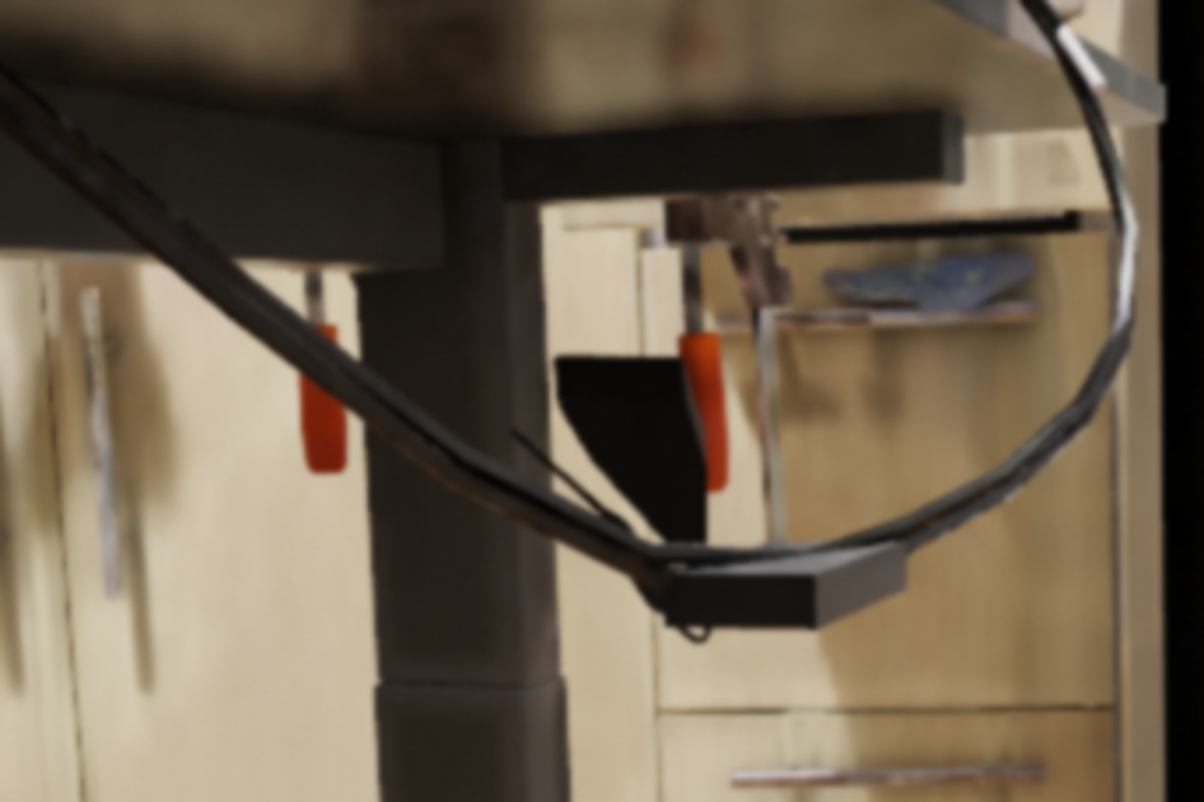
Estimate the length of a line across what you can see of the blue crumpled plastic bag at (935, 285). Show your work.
Physical size ~ 11.6 cm
Endpoints: (844, 295), (1028, 275)
Apparent size = sqrt((1028 - 844)**2 + (295 - 275)**2) = 185 px
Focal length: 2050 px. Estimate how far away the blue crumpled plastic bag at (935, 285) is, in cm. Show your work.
Depth = focal length * physical size / apparent size = 2050 * 11.6 / 185 = 128.5 cm
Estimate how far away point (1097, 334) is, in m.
1.302
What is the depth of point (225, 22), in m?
0.563
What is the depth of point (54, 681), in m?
1.420
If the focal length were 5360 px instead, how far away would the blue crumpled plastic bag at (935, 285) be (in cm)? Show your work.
Depth = focal length * physical size / apparent size = 5360 * 11.6 / 185 = 336.1 cm
